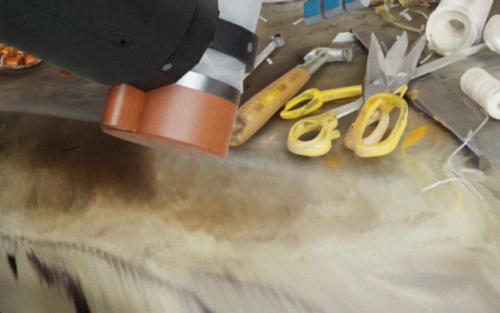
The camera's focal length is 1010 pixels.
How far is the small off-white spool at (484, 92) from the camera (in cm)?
94.3
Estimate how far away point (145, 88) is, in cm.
63.7
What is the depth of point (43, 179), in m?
1.138
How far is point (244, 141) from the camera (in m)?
1.010
